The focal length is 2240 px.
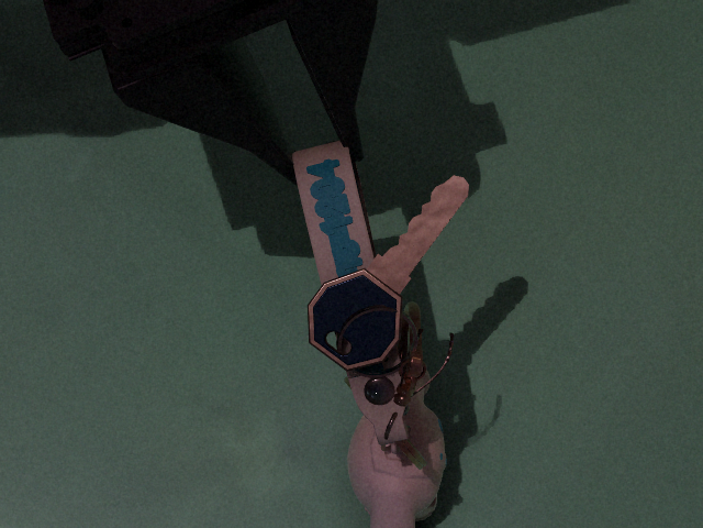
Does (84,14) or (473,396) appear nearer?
(84,14)

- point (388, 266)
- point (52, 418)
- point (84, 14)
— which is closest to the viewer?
point (84, 14)

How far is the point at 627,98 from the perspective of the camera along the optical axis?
0.699 meters

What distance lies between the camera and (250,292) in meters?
0.677

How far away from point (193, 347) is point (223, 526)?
0.181 feet

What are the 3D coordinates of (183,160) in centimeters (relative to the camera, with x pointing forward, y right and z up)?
(69.0, -5.2, 3.2)

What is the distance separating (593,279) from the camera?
0.680 m

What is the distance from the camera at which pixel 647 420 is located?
66.6 centimetres

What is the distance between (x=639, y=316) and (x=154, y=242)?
149 millimetres

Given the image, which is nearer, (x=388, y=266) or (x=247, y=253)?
(x=388, y=266)

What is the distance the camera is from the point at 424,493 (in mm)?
621

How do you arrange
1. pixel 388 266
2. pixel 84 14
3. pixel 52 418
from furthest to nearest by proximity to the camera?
pixel 52 418 → pixel 388 266 → pixel 84 14

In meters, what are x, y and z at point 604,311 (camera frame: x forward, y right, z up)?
(0.676, 0.076, -0.014)

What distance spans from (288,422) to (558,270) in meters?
0.095

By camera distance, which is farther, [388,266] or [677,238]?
[677,238]

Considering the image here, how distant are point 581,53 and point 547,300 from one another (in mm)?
82

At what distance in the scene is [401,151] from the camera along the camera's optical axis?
692 mm

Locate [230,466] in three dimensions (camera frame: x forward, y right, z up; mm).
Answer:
(660, -36, -60)

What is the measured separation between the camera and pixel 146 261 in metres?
0.680

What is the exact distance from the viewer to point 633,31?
0.706m

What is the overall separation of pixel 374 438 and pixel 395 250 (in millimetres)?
77

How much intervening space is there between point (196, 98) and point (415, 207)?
0.171 meters

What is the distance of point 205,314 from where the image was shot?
67.5cm
